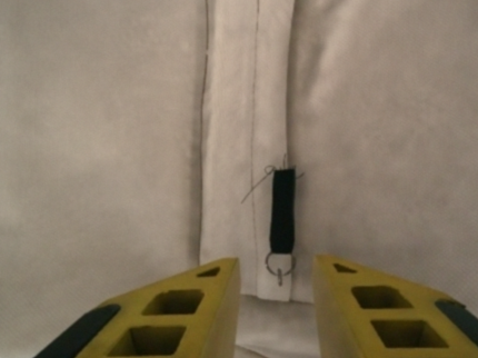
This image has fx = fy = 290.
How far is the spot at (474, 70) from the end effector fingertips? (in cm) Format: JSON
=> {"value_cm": 10.9}
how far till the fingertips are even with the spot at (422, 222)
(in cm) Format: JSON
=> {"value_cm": 2.6}
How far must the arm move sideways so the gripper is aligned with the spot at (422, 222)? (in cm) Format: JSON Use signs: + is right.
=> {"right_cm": 5.9}
